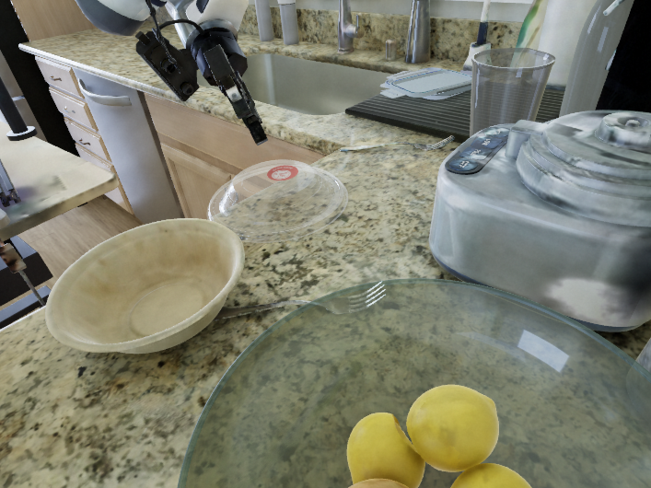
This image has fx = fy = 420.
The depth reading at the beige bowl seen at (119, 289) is 50cm.
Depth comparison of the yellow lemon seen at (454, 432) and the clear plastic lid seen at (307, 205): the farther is the clear plastic lid.
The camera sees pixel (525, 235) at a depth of 38cm.
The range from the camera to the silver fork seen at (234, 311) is 47cm.
